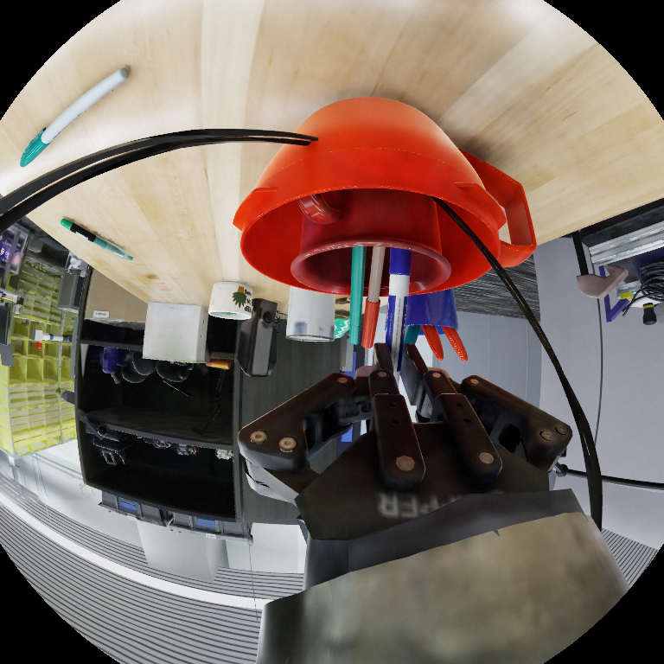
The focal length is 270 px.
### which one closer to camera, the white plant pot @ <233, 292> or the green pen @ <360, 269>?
green pen

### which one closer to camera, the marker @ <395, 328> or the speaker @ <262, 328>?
marker

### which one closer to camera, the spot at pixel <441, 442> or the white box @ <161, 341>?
spot at pixel <441, 442>

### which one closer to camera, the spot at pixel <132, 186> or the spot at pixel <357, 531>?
spot at pixel <357, 531>

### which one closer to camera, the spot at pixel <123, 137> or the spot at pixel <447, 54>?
spot at pixel <447, 54>

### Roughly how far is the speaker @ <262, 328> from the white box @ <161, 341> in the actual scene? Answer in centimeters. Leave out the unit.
30.2

